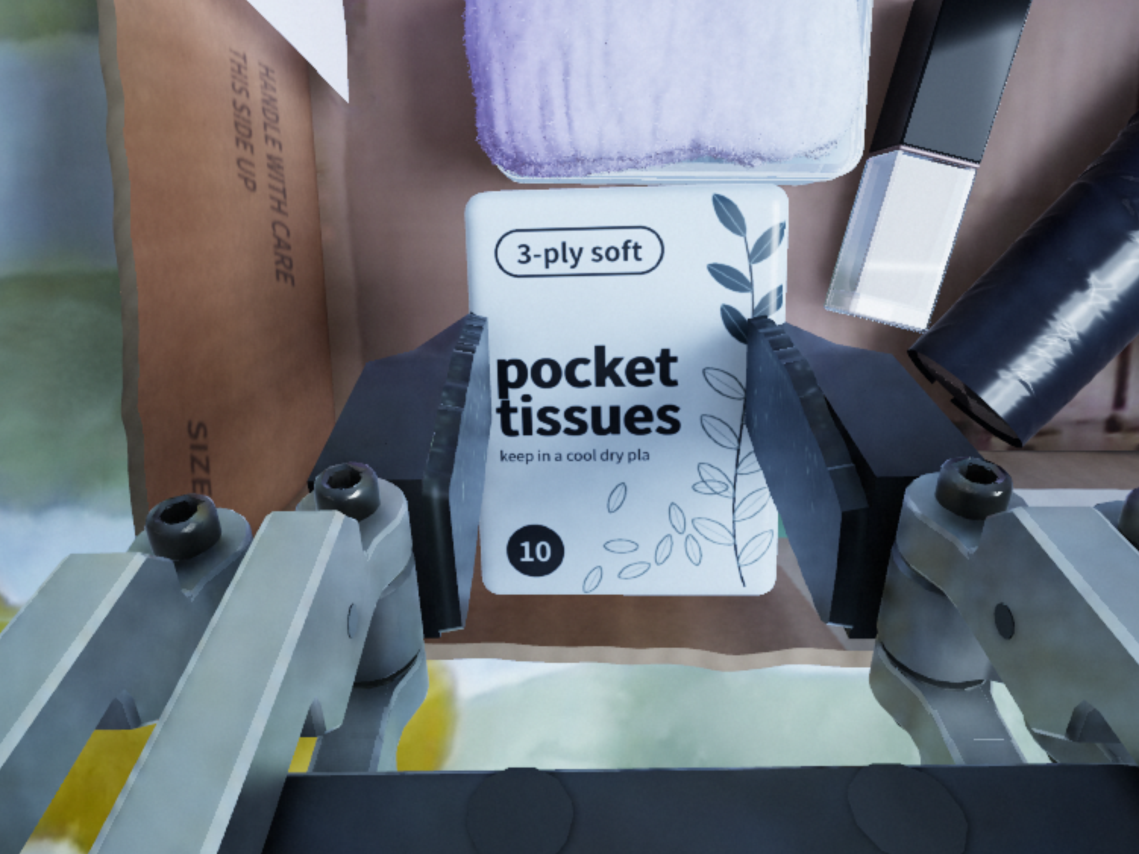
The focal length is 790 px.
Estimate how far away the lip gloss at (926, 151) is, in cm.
19.2
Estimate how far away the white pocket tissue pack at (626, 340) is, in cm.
12.0
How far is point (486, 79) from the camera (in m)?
0.161
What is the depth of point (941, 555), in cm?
6.4
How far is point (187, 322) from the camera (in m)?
0.146
